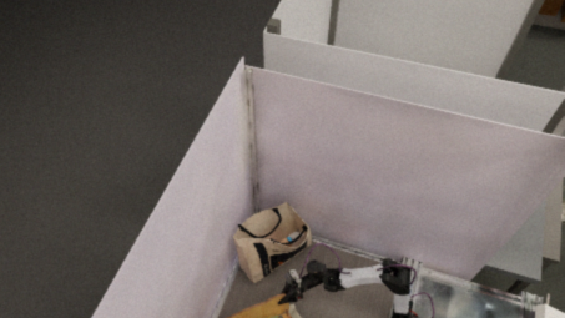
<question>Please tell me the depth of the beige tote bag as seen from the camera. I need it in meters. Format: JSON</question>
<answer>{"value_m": 2.3}</answer>
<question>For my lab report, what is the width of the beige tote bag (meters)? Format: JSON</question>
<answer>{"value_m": 0.3}</answer>
